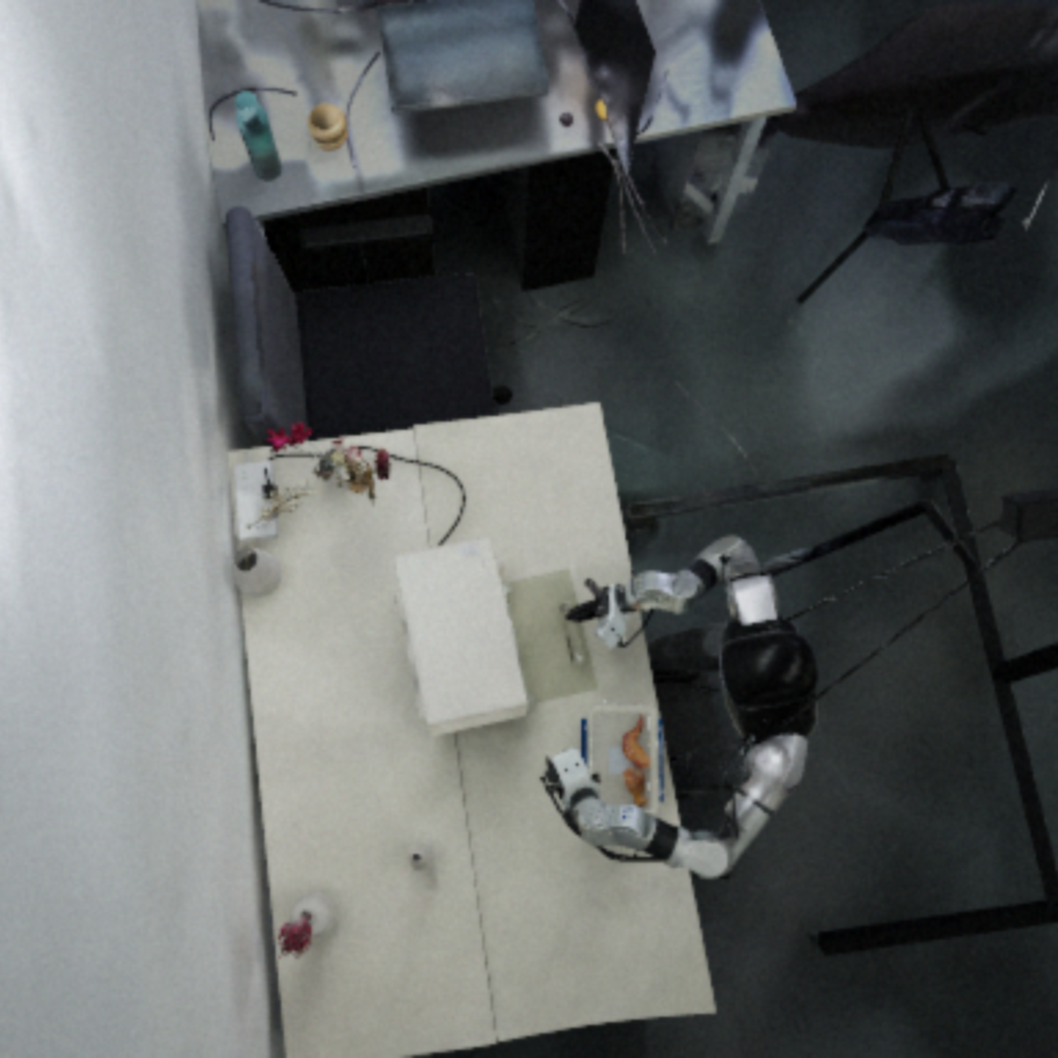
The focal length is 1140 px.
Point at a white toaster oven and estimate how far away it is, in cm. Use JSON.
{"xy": [455, 602], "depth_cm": 202.7}
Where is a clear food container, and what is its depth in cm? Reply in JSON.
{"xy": [613, 717], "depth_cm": 215.5}
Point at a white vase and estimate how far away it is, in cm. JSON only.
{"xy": [260, 585], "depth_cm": 216.3}
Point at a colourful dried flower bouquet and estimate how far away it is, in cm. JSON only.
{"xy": [345, 458], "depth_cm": 210.3}
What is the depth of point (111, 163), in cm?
169.0
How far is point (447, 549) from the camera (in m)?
2.052
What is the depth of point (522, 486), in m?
2.278
